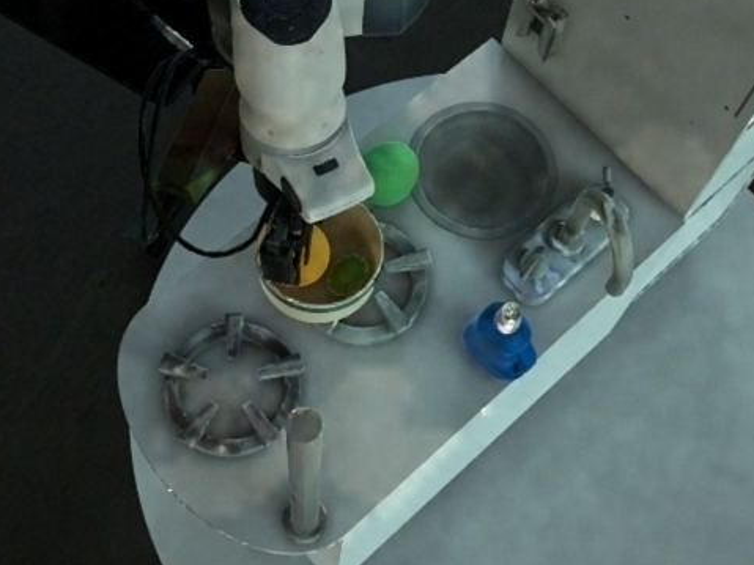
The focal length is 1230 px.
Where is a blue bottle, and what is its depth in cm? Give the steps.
Location: (479, 347)
Opposite edges: (477, 316), (530, 369)
Apparent size = √((530 − 477)² + (369 − 316)²) = 75 px
Actual size ≈ 7.3 cm
Depth = focal length × actual size ÷ apparent size = 1230 × 7.3 ÷ 75 = 119.7 cm
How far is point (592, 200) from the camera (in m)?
1.148
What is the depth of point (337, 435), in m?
1.189
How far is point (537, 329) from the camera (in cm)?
125.2
